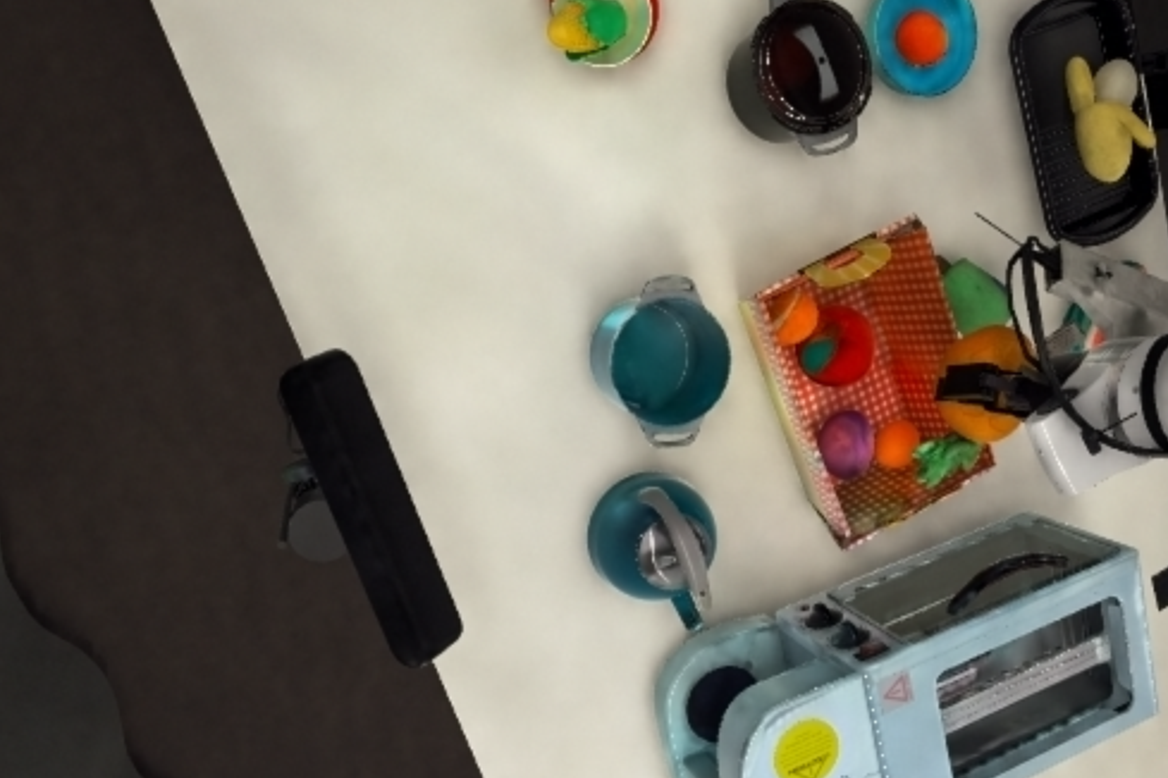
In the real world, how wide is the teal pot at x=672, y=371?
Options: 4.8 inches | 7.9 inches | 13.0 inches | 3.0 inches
4.8 inches
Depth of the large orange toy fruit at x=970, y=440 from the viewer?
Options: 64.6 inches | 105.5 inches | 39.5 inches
39.5 inches
